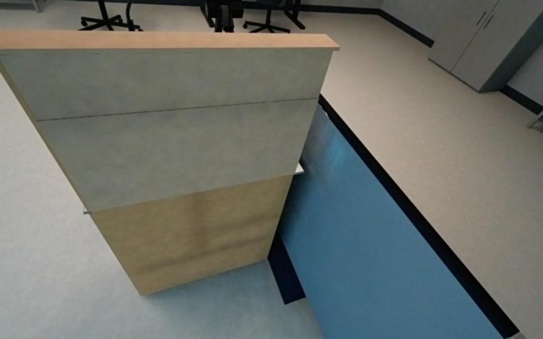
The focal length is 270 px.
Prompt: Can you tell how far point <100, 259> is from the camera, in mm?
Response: I'd say 1279 millimetres.

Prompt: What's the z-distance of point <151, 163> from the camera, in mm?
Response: Roughly 659 millimetres.

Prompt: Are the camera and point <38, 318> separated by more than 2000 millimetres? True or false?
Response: false

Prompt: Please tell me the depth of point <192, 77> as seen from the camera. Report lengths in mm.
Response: It's roughly 538 millimetres from the lens.

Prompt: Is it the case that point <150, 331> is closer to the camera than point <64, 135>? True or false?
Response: false

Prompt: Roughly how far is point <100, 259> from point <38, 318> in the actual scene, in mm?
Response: They're about 292 millimetres apart.

